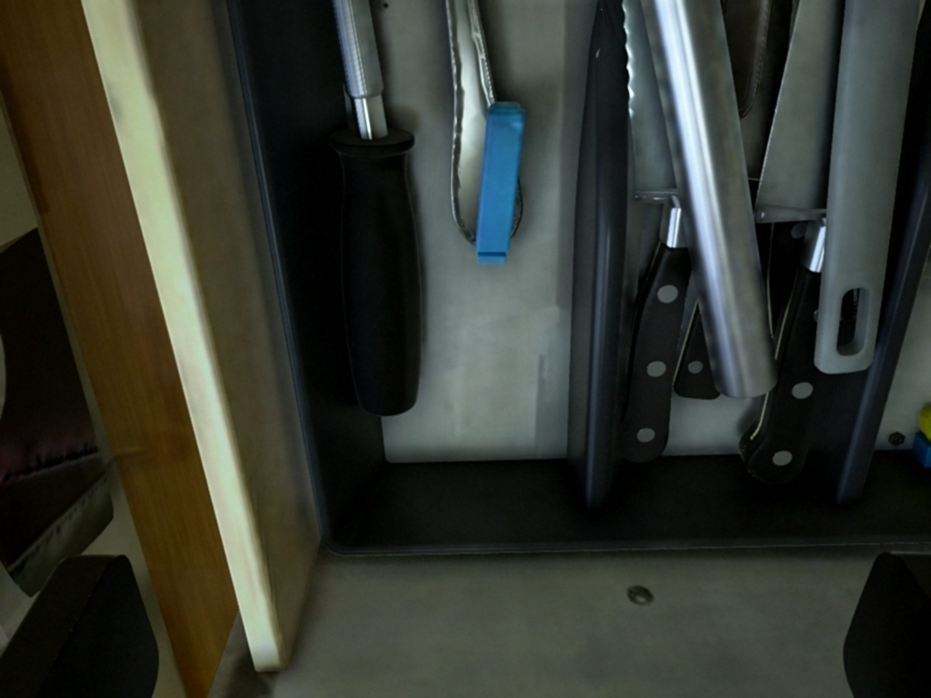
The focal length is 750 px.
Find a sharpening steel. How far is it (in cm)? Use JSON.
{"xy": [391, 296], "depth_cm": 26.9}
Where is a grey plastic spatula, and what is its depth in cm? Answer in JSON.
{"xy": [886, 38], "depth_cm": 21.9}
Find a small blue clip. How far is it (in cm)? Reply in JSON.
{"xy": [493, 188], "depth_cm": 25.8}
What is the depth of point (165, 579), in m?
1.37
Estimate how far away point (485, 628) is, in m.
0.29
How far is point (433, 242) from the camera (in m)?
0.29
